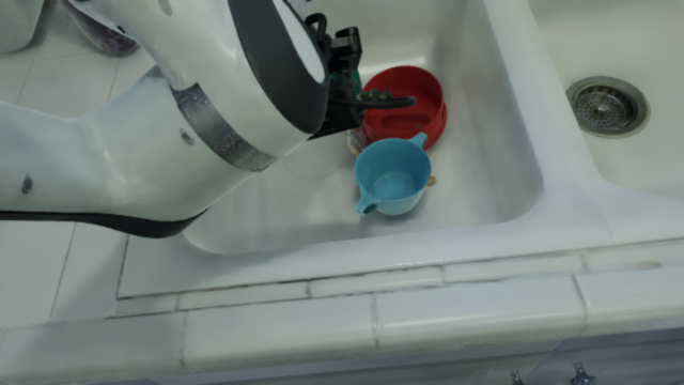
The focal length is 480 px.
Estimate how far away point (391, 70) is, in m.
0.70
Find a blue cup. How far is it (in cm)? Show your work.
Position in the image: (404, 181)
Edge pixels: (391, 138), (394, 214)
Size in the image = √((394 - 391)² + (214 - 138)²) = 76 px
Real size ≈ 10.2 cm
Depth = focal length × real size / size in the image = 480 × 10.2 / 76 = 64.4 cm
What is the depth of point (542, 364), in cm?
59.9
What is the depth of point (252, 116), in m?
0.27
